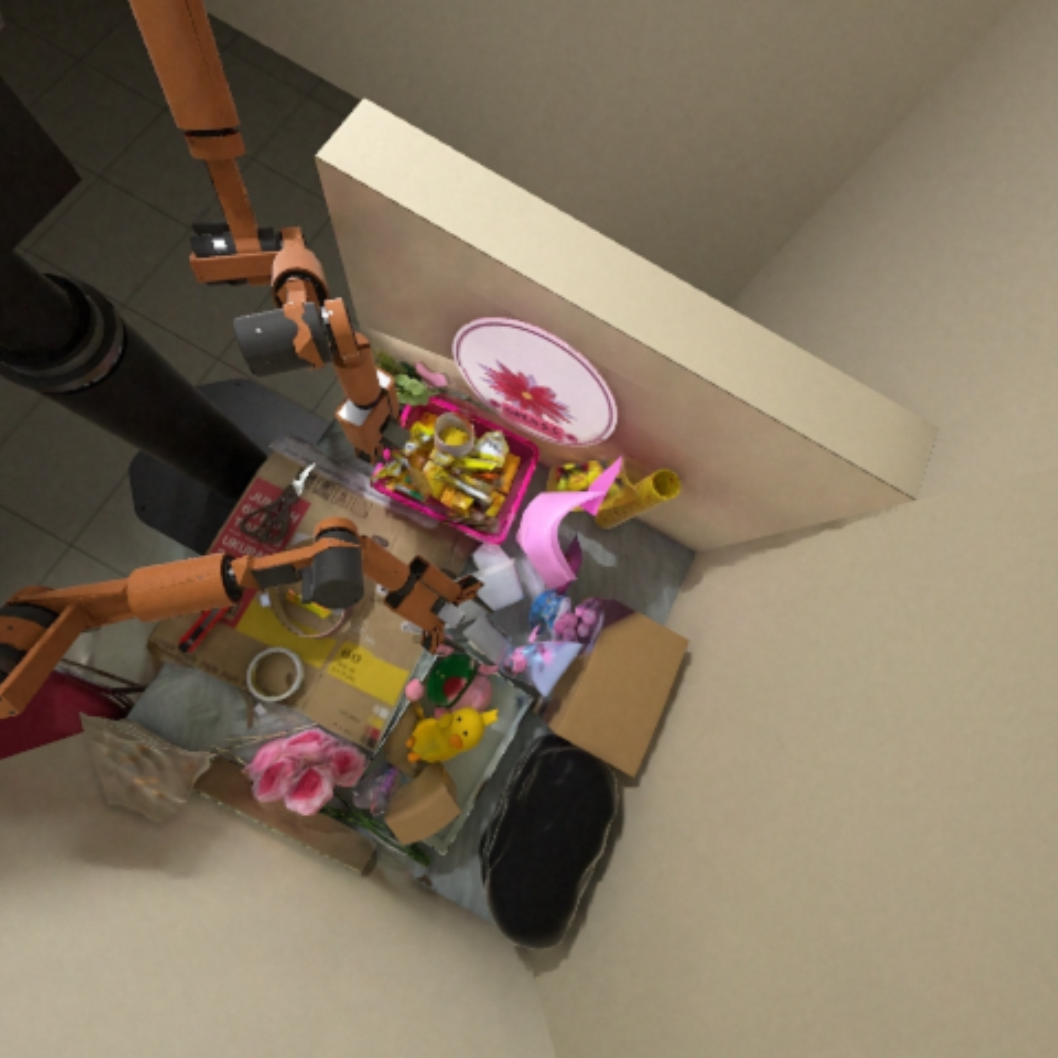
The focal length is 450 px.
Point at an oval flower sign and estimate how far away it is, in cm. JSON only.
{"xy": [523, 371], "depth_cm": 69.9}
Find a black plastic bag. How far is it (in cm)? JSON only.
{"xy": [532, 858], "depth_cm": 66.9}
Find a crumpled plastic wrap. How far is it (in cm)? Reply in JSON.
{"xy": [137, 774], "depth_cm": 66.8}
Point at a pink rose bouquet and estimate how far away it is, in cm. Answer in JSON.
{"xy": [303, 779], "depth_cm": 76.5}
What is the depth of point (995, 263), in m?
0.629
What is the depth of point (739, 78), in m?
1.296
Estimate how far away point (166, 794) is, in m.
0.671
